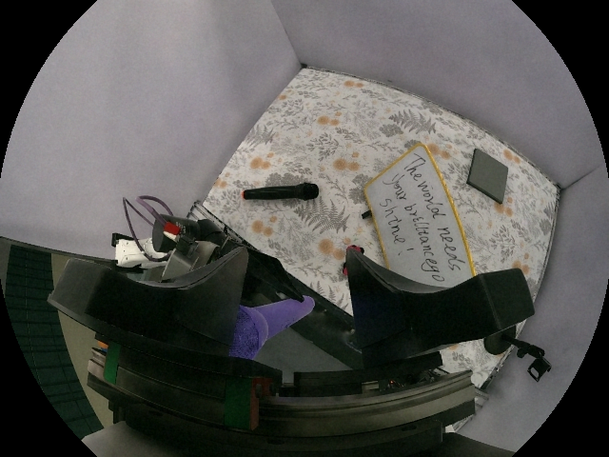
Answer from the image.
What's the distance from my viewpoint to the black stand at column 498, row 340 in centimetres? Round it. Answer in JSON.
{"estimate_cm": 34}
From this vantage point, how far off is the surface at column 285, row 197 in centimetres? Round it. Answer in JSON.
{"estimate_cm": 58}
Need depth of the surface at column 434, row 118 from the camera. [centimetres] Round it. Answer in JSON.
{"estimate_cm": 53}
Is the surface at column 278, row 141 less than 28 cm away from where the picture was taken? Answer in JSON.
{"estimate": false}
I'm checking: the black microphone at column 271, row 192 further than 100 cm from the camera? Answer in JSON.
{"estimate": false}
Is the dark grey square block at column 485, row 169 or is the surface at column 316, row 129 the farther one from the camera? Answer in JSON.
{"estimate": "surface at column 316, row 129"}
